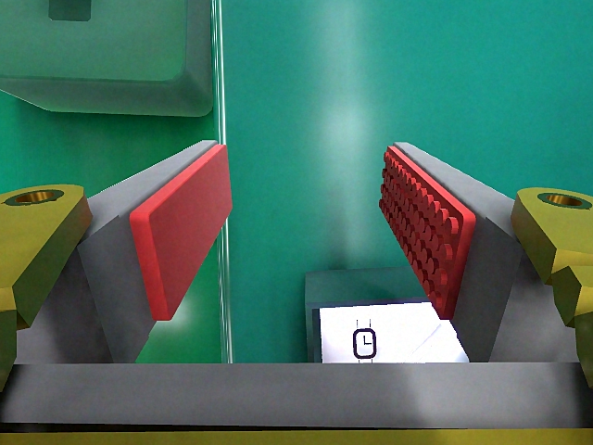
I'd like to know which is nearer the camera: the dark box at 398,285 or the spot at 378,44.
the dark box at 398,285
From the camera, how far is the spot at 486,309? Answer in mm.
48 mm
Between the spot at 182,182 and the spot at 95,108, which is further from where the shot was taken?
the spot at 95,108
